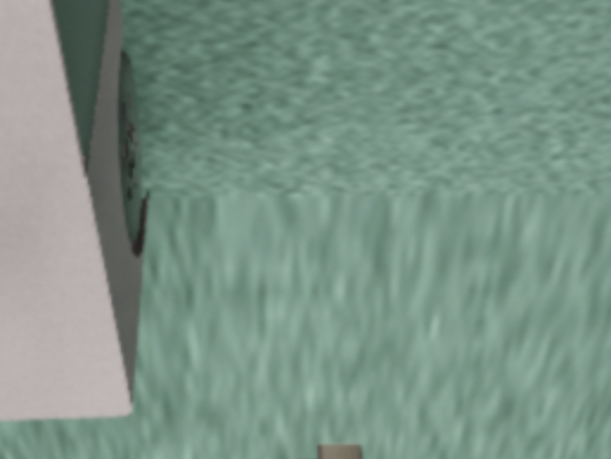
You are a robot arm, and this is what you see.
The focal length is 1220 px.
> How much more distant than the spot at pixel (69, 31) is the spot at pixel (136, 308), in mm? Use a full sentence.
Along the optical axis, the spot at pixel (136, 308) is offset behind the spot at pixel (69, 31) by 298 mm.
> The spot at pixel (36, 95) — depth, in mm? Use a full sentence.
The image puts the spot at pixel (36, 95) at a depth of 793 mm.
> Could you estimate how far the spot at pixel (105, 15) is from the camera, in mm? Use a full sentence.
The range from the camera to the spot at pixel (105, 15) is 966 mm.
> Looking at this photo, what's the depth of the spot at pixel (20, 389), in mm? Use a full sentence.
The distance from the camera to the spot at pixel (20, 389) is 1021 mm.
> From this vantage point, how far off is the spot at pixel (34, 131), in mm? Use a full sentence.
The estimated depth of the spot at pixel (34, 131) from the camera is 816 mm.
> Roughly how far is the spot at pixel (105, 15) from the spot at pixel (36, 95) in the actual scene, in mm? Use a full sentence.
The segment joining the spot at pixel (105, 15) and the spot at pixel (36, 95) has a length of 192 mm.
